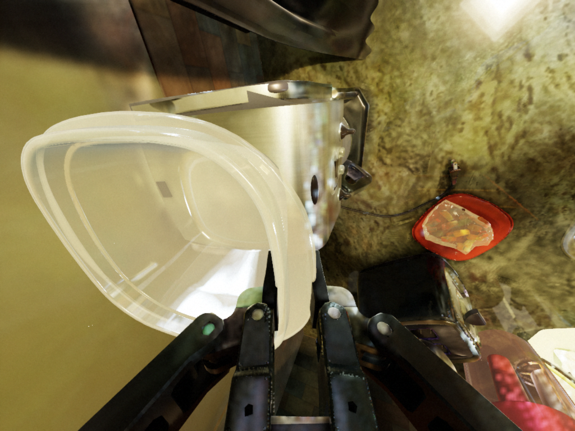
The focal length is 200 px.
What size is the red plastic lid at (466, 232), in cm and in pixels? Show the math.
True span ≈ 16.2 cm
Endpoints: (436, 202), (485, 251)
Span in pixels = √((485 - 436)² + (251 - 202)²) = 69 px
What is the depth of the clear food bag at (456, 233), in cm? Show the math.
True span ≈ 9.7 cm
Endpoints: (451, 247), (467, 209)
Span in pixels = √((467 - 451)² + (247 - 209)²) = 41 px
Depth = focal length · true span / span in pixels = 200 · 9.7 / 41 = 47.3 cm
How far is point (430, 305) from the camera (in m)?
0.42
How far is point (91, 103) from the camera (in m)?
0.21
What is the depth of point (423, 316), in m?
0.41
